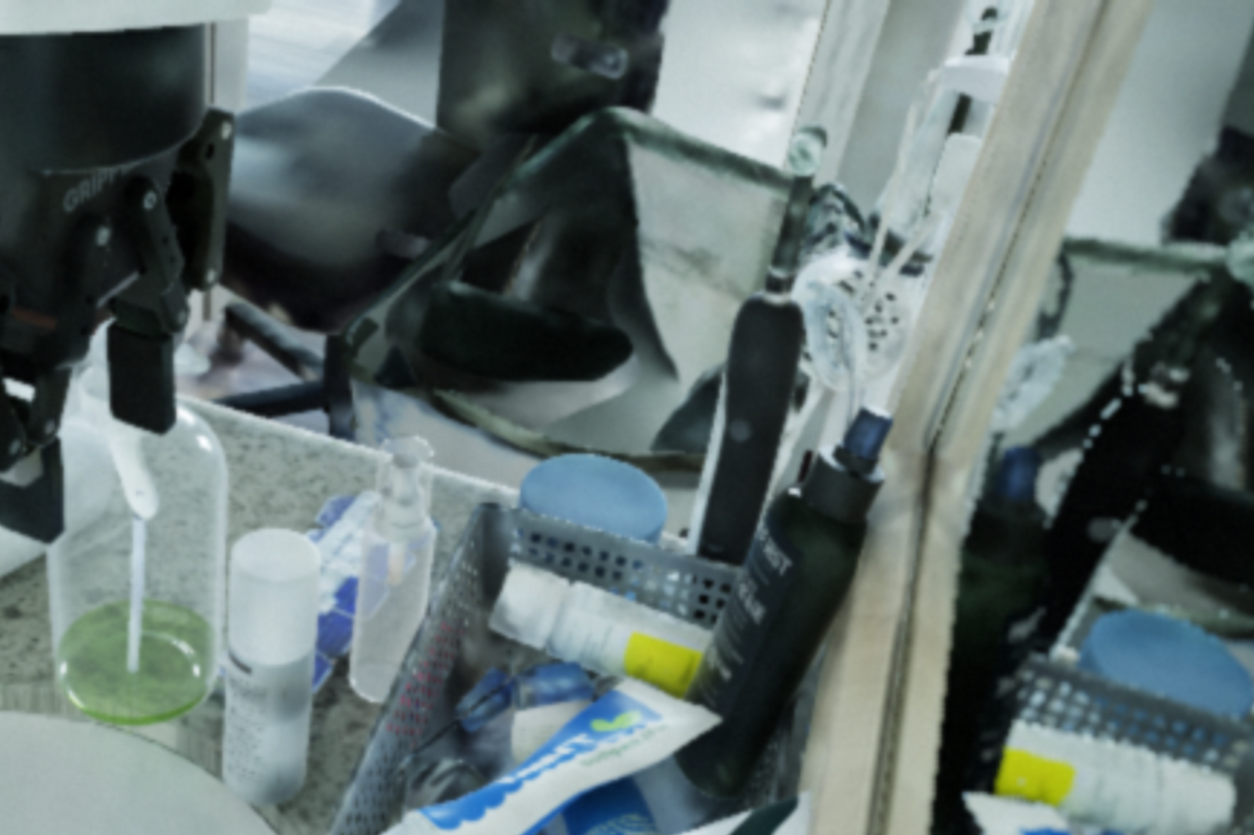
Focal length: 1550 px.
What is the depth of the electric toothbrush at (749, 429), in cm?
65.1
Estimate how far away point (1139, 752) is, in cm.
22.9
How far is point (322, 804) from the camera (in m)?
0.640
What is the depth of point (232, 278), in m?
1.863
